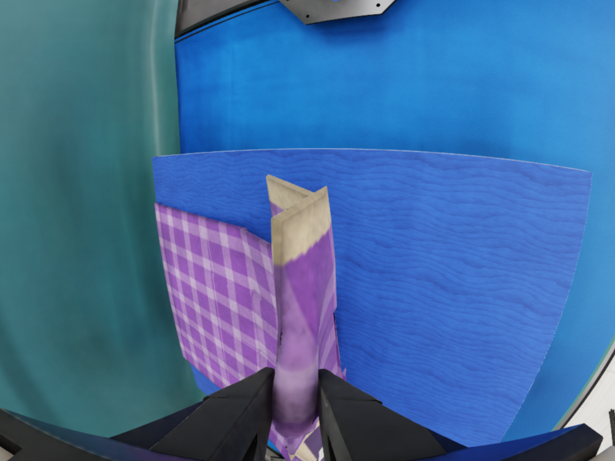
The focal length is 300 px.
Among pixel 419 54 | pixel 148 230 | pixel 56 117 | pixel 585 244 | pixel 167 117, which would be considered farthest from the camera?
pixel 148 230

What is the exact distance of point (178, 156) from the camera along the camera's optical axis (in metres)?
0.344

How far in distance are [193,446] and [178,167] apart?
361 millimetres

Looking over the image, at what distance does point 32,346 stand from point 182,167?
1.501ft

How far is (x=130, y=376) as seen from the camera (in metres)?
0.558

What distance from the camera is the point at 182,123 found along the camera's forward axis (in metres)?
0.492

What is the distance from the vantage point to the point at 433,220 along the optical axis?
183 millimetres

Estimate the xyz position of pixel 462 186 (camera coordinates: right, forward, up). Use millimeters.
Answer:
(94, 166, 27)

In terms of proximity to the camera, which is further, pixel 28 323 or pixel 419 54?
pixel 28 323

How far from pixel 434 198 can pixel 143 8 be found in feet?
1.891

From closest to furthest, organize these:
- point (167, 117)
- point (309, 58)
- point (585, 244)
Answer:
point (585, 244) < point (309, 58) < point (167, 117)

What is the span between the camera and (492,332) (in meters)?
0.171

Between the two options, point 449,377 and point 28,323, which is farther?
point 28,323

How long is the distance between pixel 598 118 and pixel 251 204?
326mm

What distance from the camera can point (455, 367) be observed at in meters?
0.193

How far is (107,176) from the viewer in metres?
0.452

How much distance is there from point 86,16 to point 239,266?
1.619 ft

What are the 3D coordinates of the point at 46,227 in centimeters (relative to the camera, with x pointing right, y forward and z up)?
(-43.6, 37.6, 0.5)

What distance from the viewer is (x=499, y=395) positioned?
173mm

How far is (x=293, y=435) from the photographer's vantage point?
77mm

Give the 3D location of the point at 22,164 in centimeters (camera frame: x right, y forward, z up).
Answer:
(-44.5, 31.8, 10.3)

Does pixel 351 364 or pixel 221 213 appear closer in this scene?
pixel 351 364

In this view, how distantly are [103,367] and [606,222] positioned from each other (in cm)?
82.2
